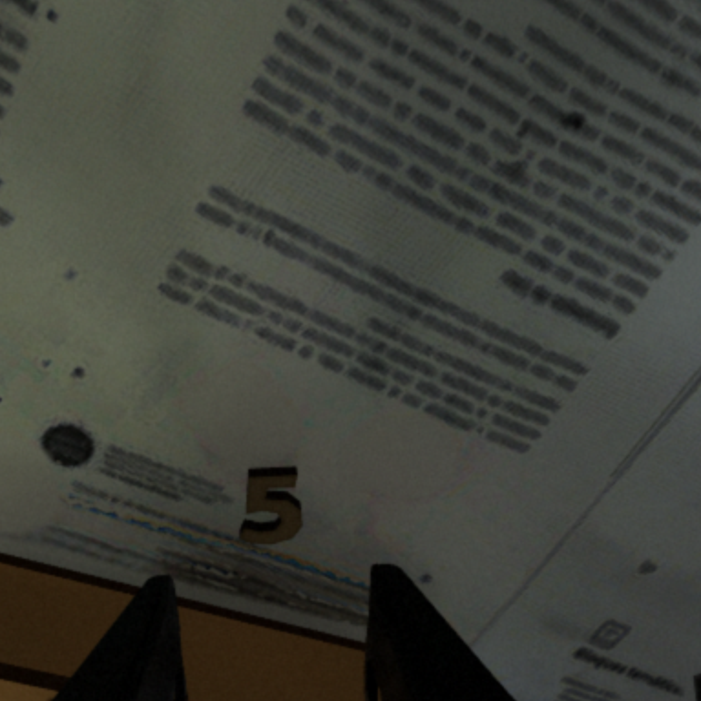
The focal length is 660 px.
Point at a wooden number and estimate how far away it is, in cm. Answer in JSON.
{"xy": [283, 504], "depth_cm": 12.0}
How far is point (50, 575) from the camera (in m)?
0.125
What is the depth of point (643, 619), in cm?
14.1
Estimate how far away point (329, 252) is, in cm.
10.4
